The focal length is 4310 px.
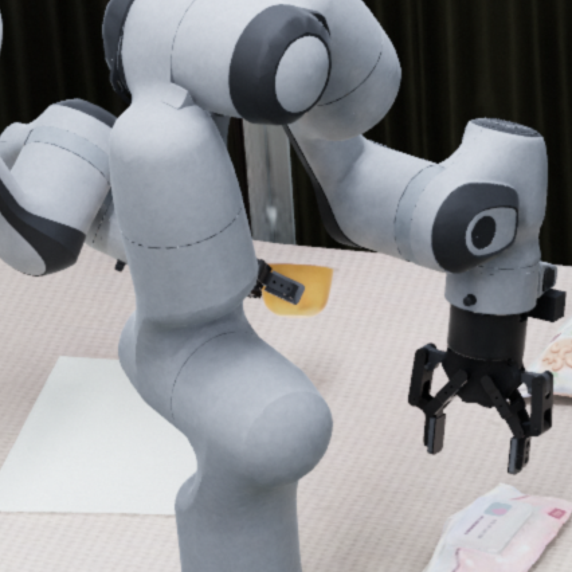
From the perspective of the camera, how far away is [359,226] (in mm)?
4030

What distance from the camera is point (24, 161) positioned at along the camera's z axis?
4.292 metres

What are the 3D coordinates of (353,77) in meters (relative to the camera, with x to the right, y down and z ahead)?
(0.060, -0.183, 3.786)

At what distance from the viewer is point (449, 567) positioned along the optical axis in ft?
13.632

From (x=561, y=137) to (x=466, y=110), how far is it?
118 mm

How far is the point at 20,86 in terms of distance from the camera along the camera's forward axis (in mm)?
5241

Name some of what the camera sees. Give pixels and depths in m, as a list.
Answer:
- orange pudding cup (318, 293): 4.385 m

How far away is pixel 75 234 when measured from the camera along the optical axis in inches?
168.35

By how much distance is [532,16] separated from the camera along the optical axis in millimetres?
5074

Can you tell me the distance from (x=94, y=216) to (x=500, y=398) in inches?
18.68

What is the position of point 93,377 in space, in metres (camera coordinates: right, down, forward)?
(-0.202, 0.096, 4.518)

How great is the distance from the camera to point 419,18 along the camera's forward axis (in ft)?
16.755

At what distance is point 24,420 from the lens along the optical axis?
4461mm
